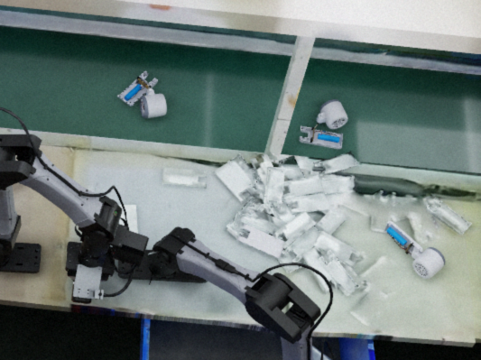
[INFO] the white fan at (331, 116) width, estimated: 0.2 feet
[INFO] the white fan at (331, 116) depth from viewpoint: 10.1 feet
